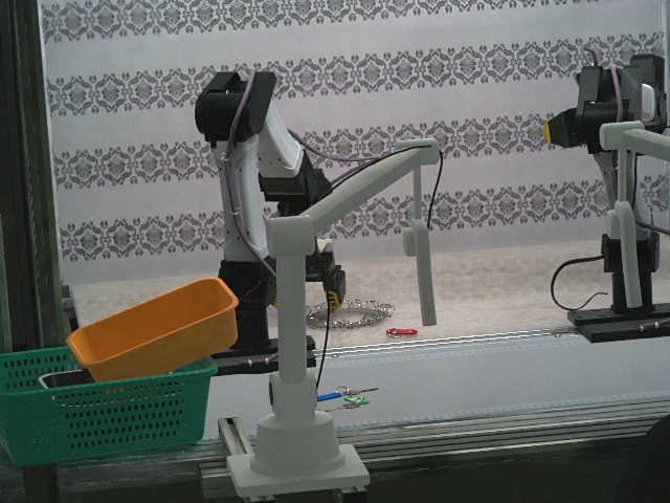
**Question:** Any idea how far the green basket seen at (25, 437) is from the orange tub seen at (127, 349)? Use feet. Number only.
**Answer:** 0.8

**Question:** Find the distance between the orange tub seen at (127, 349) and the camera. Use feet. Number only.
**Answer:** 12.5

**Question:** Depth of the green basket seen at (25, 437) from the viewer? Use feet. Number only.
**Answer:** 11.8

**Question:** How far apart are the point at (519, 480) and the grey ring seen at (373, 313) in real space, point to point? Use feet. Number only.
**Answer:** 6.5

